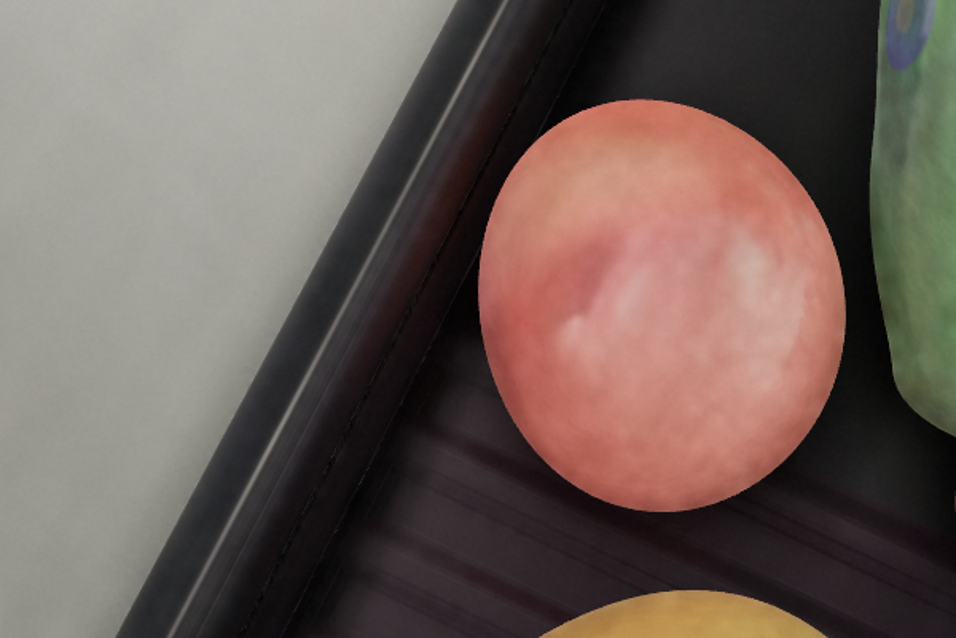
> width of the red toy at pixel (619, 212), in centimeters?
I'd say 5.0 cm.
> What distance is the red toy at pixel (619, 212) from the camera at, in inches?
The red toy at pixel (619, 212) sits about 7.2 in away.
